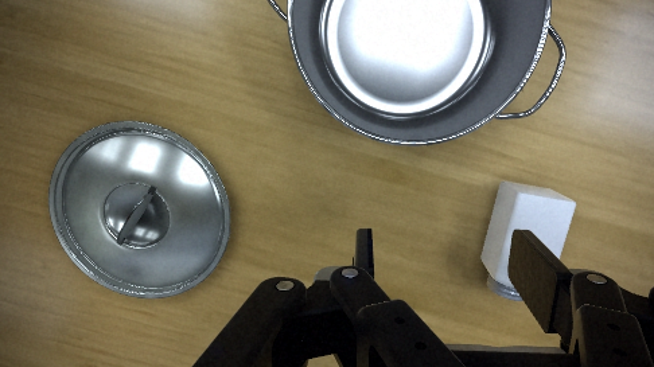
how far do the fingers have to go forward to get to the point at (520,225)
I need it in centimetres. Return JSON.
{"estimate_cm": 6}
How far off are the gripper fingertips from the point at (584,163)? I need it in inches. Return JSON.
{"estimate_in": 6}
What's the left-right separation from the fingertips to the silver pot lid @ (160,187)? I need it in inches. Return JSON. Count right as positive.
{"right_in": -6}
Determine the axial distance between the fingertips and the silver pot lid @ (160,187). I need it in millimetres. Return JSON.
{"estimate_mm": 87}
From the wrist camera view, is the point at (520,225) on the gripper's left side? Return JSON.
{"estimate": false}
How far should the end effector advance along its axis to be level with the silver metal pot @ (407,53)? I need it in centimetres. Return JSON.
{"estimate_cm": 10}
